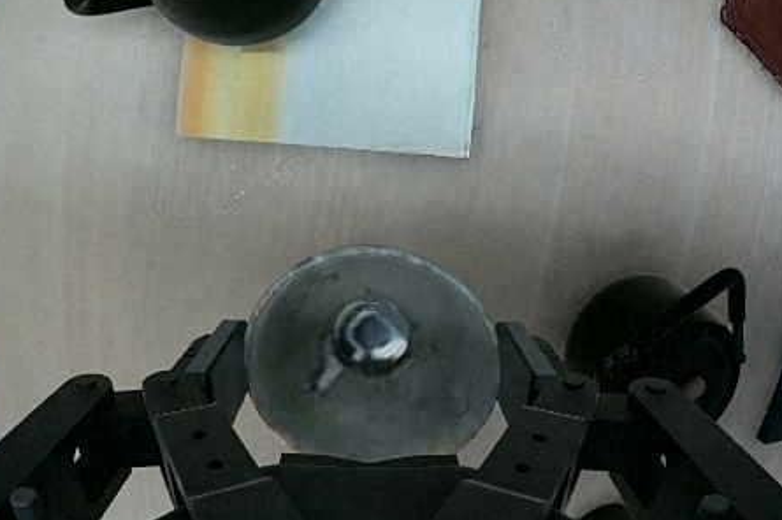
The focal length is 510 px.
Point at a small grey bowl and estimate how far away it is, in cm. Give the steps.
Pixel: (375, 390)
Edges: (242, 353), (500, 353)
Size in pixels = 500 - 242 = 258 px
True size ≈ 7.2 cm
Depth = focal length * true size / size in pixels = 510 * 7.2 / 258 = 14.2 cm
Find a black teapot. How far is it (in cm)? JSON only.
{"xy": [647, 308], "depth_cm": 22.3}
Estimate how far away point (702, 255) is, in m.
0.267
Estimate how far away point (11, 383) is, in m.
0.269
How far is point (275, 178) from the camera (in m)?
0.253
